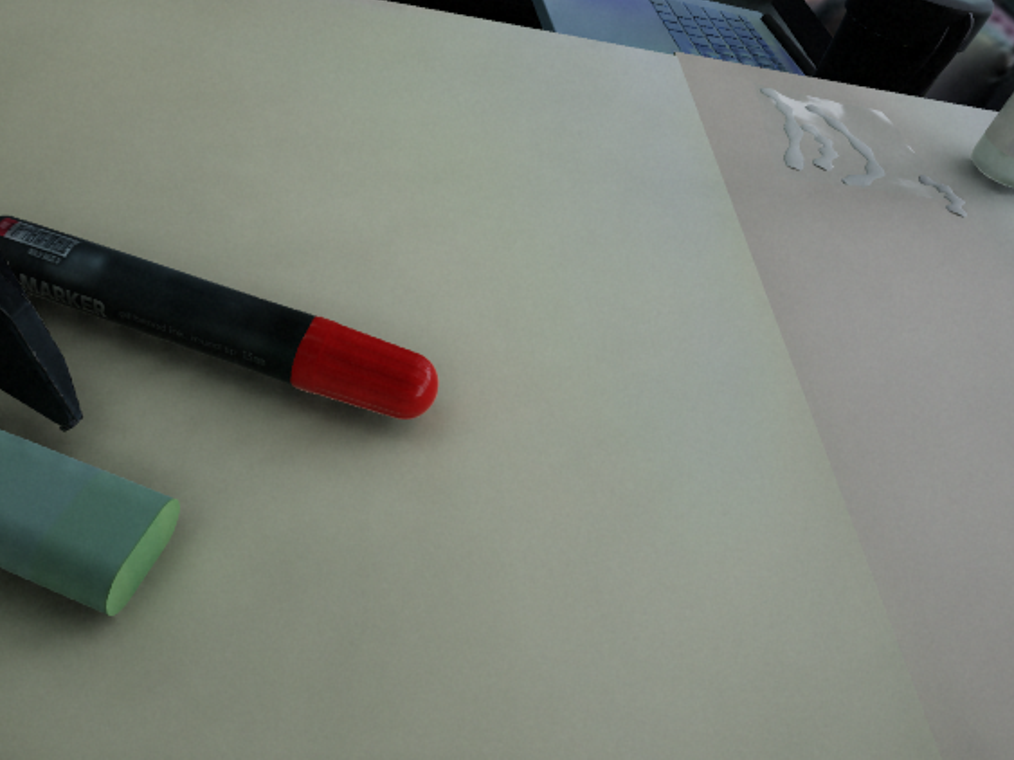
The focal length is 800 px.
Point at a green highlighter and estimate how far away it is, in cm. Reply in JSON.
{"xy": [8, 505], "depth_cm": 15.8}
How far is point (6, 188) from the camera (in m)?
0.246
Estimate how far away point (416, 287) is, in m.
0.248
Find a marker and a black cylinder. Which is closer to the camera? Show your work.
Marker: pixel (249, 344), depth ≈ 19.9 cm
Black cylinder: pixel (872, 60), depth ≈ 49.1 cm
Compare the depths: 19.9 < 49.1
Answer: marker
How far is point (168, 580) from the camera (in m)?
0.169
